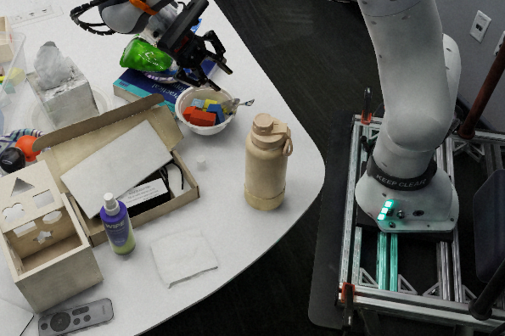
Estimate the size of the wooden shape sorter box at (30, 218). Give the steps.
True size ≈ 28.1 cm
Edges: (9, 174), (68, 297)
Apparent size = sqrt((68 - 9)^2 + (297 - 174)^2) = 136 px
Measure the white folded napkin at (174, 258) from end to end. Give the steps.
True size ≈ 11.5 cm
Edges: (157, 267), (207, 244)
Apparent size = sqrt((207 - 157)^2 + (267 - 244)^2) = 55 px
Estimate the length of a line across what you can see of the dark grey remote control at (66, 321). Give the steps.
True size ≈ 14.2 cm
Edges: (38, 330), (112, 308)
Apparent size = sqrt((112 - 38)^2 + (330 - 308)^2) = 77 px
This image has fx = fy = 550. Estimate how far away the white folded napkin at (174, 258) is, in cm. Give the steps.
Depth = focal length * true size / apparent size = 550 * 11.5 / 55 = 115.0 cm
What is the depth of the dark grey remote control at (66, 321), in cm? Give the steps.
Depth = focal length * true size / apparent size = 550 * 14.2 / 77 = 101.4 cm
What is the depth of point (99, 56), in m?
1.564
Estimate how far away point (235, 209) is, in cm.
124.6
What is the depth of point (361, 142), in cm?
133.6
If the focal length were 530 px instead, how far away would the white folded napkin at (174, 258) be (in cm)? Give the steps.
Depth = focal length * true size / apparent size = 530 * 11.5 / 55 = 110.8 cm
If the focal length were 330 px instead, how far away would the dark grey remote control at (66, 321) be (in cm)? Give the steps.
Depth = focal length * true size / apparent size = 330 * 14.2 / 77 = 60.9 cm
